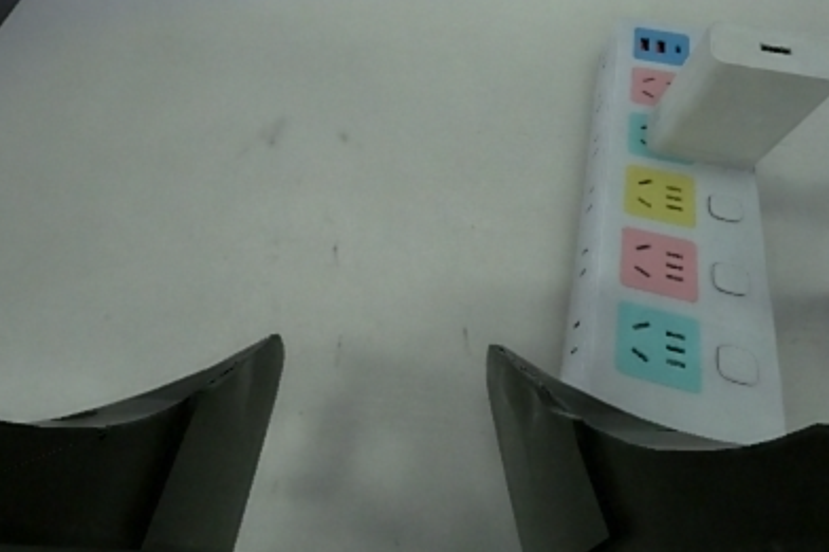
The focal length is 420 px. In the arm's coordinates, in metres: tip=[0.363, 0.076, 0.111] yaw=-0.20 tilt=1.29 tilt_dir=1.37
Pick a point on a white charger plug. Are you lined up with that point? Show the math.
White charger plug: at (749, 77)
Going straight down, the gripper lands at: (387, 386)
Offset right in the picture ≈ 0.156 m
Offset up in the picture ≈ 0.116 m
Picture right, in the arm's axes = (cos(yaw), sin(yaw)) = (cos(-0.20), sin(-0.20)) = (0.980, -0.199)
Picture up, in the arm's axes = (-sin(yaw), cos(yaw)) = (0.199, 0.980)
Move = offset right × picture right + offset up × picture up = 0.156 × (0.980, -0.199) + 0.116 × (0.199, 0.980) = (0.176, 0.083) m
New position = tip + move = (0.363, 0.076) + (0.176, 0.083) = (0.539, 0.159) m
Distance to move = √(0.176² + 0.083²) = 0.195 m
Lined up (within 0.02 m)? 0.195 ≥ 0.02, so no
